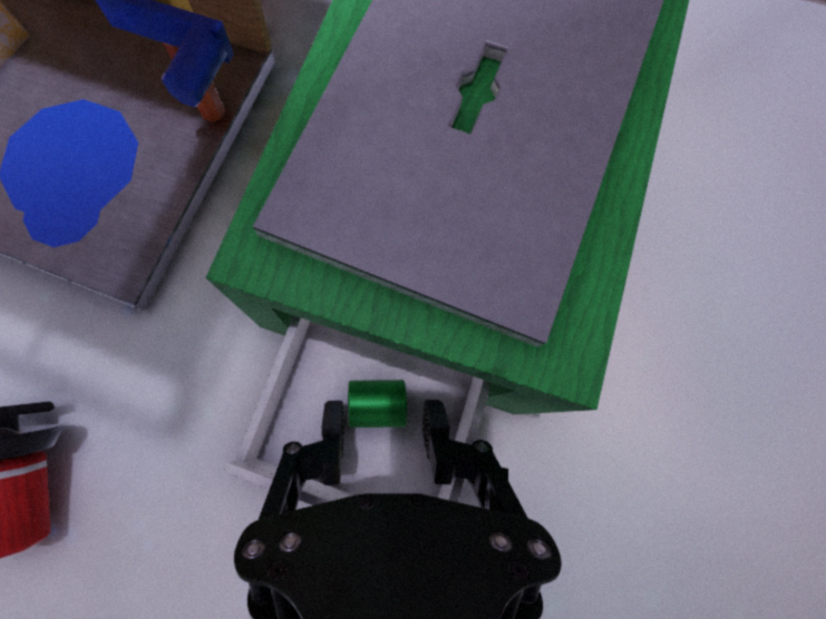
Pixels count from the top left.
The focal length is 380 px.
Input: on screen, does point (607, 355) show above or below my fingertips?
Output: Above.
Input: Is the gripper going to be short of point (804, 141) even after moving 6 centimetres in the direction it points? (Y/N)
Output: Y.
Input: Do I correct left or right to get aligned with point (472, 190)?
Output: Right.
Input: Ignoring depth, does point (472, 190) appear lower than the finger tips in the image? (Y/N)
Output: N.
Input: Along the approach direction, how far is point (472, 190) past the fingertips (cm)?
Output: 1.7 centimetres.
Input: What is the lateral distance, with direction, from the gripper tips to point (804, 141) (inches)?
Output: Right 10.2 inches.
